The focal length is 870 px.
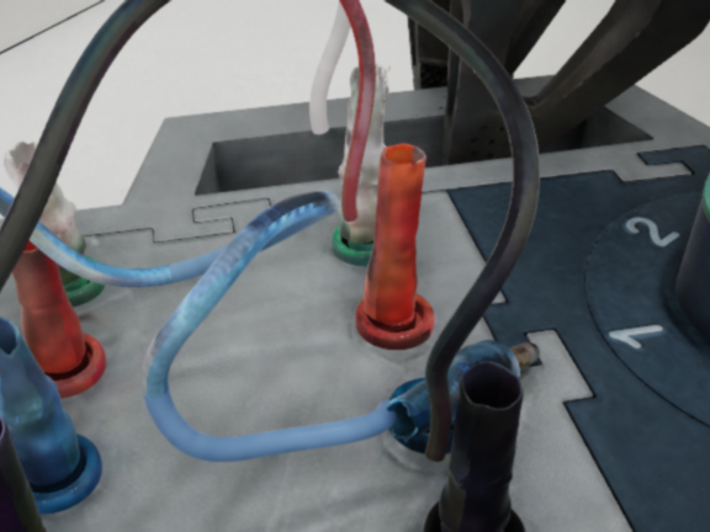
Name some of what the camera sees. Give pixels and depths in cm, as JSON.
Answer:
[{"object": "black cable", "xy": [58, 136], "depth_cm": 6.8}, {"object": "blue cable", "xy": [242, 249], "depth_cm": 8.8}]

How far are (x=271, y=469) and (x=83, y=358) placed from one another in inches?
1.54

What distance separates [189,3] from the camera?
48.6 centimetres

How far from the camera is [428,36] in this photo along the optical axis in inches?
8.65

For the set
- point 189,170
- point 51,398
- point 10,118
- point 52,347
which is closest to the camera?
point 51,398

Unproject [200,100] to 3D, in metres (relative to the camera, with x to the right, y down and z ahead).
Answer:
(-0.071, -0.076, 0.397)

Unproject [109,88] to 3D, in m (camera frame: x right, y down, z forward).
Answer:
(-0.116, -0.084, 0.407)

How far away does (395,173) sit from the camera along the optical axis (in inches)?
5.21

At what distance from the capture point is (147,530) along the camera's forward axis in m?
0.12

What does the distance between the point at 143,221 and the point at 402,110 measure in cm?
7.3

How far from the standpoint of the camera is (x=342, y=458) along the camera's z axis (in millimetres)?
130

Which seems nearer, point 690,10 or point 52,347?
point 52,347

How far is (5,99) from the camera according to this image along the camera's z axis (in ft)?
1.31

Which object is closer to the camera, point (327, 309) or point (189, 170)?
point (327, 309)

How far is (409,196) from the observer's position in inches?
5.31

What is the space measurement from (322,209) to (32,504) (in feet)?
0.15

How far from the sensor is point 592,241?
0.566ft

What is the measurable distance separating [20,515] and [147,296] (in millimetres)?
70
